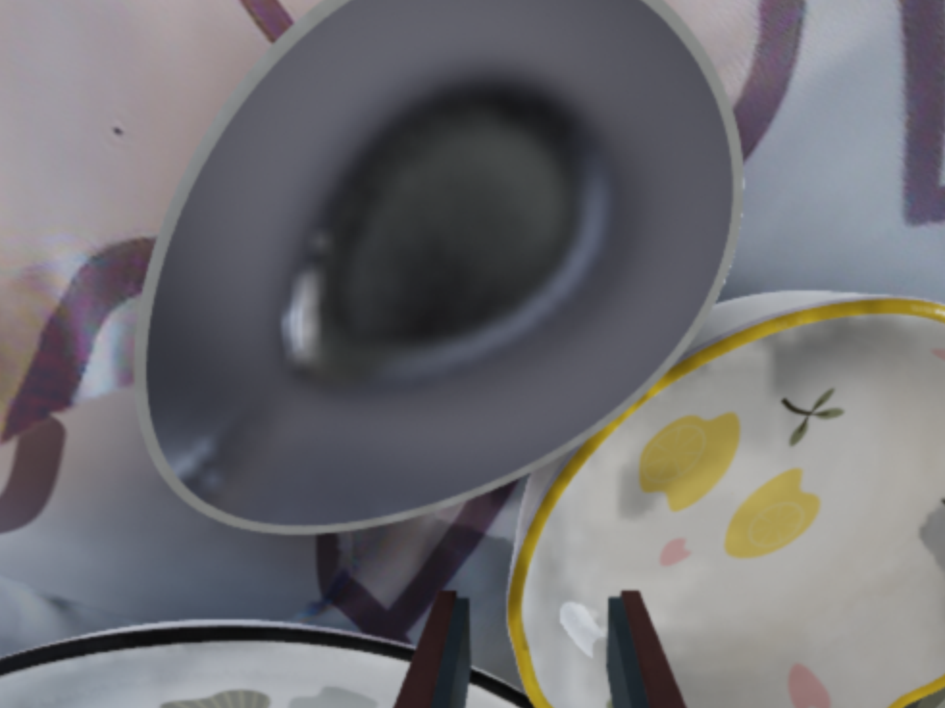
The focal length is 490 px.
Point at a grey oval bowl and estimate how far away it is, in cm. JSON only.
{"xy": [316, 276], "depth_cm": 12.0}
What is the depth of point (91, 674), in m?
0.13
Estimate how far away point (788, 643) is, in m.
0.17
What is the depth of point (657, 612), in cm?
16.6
